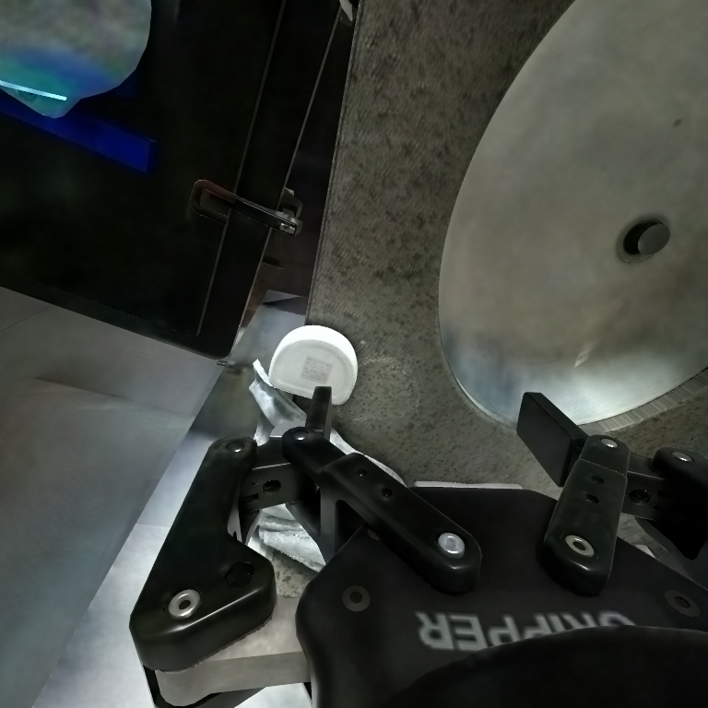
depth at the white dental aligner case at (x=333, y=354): 12.0 inches
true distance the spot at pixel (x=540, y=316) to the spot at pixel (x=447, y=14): 14.0 inches
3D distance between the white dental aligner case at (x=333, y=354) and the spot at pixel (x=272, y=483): 7.8 inches
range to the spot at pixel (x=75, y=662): 13.1 inches
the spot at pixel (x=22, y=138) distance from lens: 13.0 inches
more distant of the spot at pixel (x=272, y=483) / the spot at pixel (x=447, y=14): the spot at pixel (x=447, y=14)
